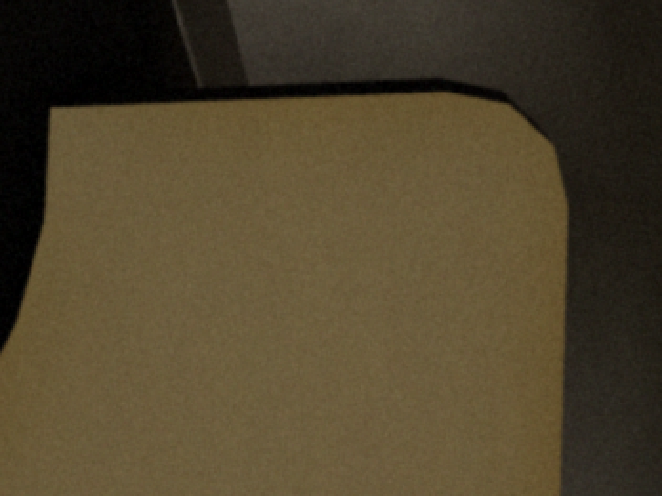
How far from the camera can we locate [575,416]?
949 mm

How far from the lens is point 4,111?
111 mm

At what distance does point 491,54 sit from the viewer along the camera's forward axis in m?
0.898

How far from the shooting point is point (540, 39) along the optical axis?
897 millimetres

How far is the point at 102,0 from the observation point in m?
0.110

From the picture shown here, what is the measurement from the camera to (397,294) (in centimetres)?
11.2

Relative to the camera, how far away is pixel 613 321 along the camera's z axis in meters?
0.937
